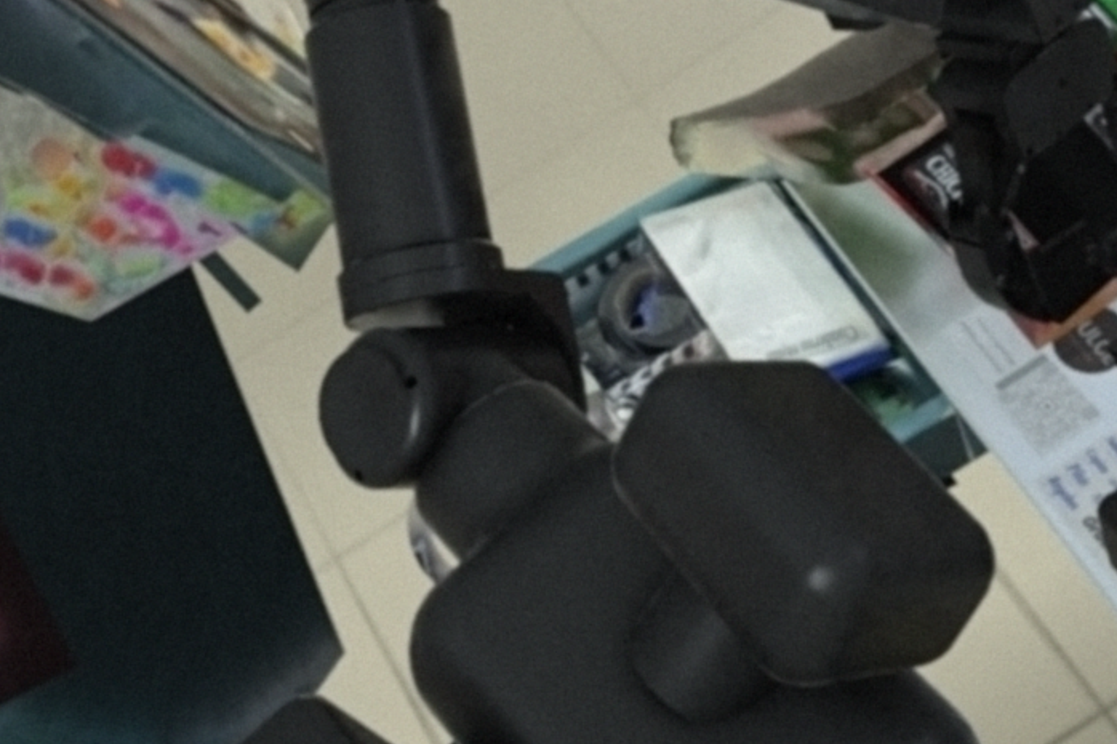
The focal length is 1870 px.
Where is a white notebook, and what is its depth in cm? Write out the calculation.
Position in the image: (752, 285)
Endpoints: (715, 335), (824, 248)
Apparent span = sqrt((824 - 715)^2 + (335 - 248)^2) = 139 px
Actual span ≈ 10.4 cm
Distance from the camera = focal length * actual span / apparent span = 1870 * 10.4 / 139 = 139.9 cm
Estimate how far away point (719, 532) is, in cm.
76.0
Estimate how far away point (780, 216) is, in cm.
135.6
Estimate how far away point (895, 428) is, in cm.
126.0
